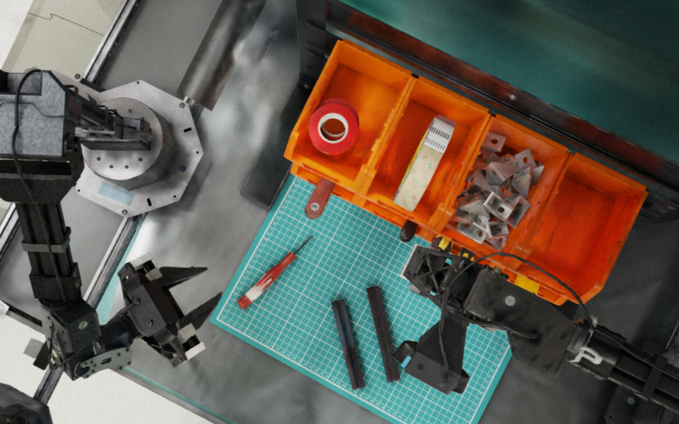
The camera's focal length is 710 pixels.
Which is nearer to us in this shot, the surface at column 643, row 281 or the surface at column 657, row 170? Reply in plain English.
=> Going with the surface at column 657, row 170.
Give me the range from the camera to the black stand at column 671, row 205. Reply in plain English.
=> About 88.0 cm.
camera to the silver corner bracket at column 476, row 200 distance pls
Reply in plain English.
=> It's 88.2 cm away.
